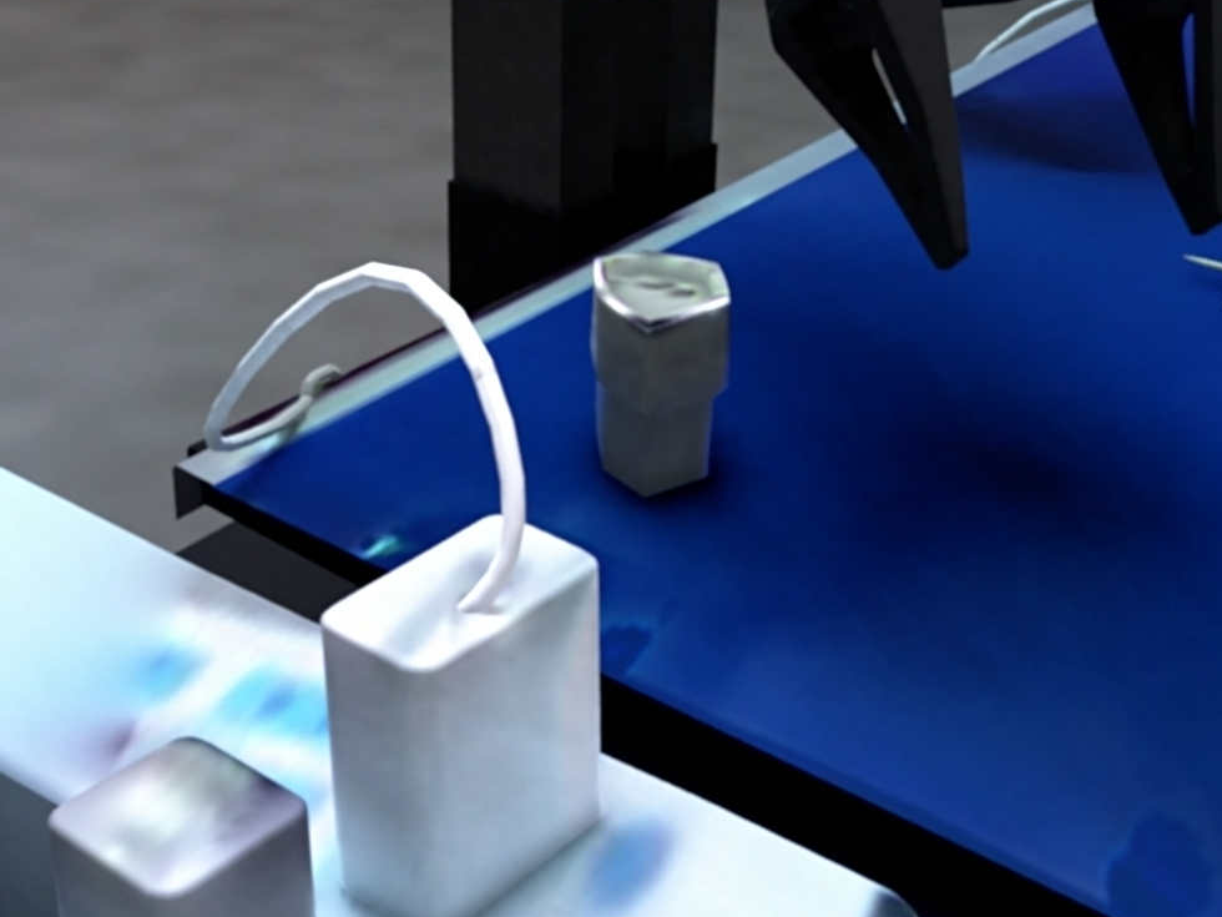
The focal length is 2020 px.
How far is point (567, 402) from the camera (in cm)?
58.6
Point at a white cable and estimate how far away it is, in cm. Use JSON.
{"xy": [489, 391], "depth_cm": 33.2}
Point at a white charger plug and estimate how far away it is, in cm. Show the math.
Pixel: (485, 706)
Edge pixels: (454, 536), (480, 909)
Size in pixels = √((480 − 454)² + (909 − 536)²) = 374 px
Real size ≈ 6.4 cm
Distance from the camera = focal length × real size / size in pixels = 2020 × 6.4 / 374 = 34.6 cm
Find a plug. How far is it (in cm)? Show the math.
Pixel: (183, 881)
Edge pixels: (57, 897), (311, 863)
Size in pixels = √((311 − 57)² + (897 − 863)²) = 256 px
Real size ≈ 4.0 cm
Distance from the camera = focal length × real size / size in pixels = 2020 × 4.0 / 256 = 31.6 cm
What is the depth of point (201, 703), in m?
0.397
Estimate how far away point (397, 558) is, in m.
0.508
